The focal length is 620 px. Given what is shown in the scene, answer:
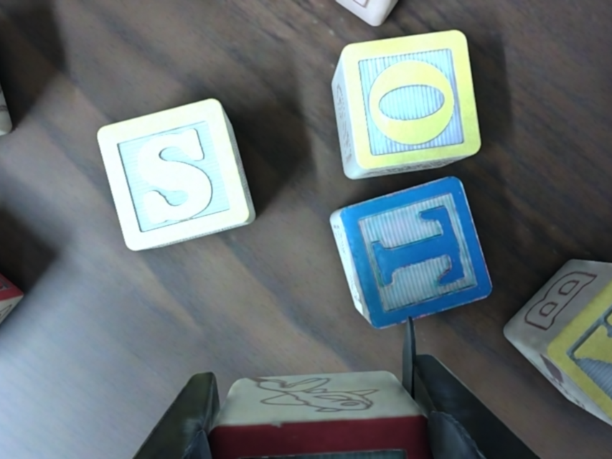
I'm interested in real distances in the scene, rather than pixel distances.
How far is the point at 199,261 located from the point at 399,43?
7.9 centimetres

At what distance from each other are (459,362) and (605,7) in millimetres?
110

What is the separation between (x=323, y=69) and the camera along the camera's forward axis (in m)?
0.175

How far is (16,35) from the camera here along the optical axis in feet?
0.565

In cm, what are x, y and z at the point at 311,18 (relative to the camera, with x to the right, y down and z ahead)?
(0.2, -6.0, 17.5)

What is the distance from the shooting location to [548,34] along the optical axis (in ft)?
0.583

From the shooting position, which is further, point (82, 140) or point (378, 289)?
point (82, 140)

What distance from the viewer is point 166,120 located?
0.144 m

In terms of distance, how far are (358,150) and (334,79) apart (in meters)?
0.030

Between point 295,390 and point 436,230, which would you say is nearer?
point 295,390

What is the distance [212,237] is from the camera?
17.4cm

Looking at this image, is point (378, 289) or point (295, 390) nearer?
point (295, 390)

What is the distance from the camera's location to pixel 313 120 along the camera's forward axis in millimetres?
175

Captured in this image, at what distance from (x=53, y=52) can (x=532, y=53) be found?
135mm

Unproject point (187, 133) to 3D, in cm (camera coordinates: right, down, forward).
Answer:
(-2.7, -2.2, 14.4)

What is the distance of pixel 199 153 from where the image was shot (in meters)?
0.144

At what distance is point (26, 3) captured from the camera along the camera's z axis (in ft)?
0.565
